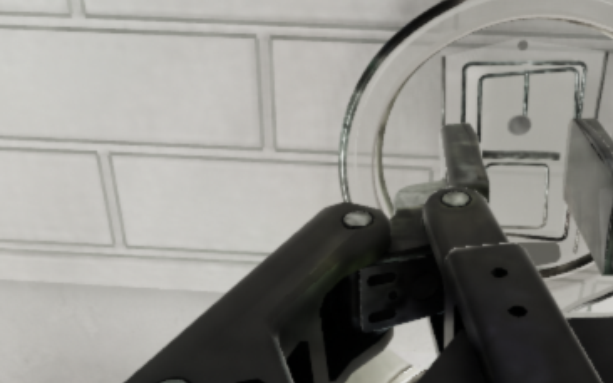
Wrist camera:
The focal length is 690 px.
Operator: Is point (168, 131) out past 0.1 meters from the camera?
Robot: yep
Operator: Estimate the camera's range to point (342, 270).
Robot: ~0.112 meters
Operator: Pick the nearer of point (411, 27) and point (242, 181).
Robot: point (411, 27)
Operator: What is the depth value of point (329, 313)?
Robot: ~0.133 meters
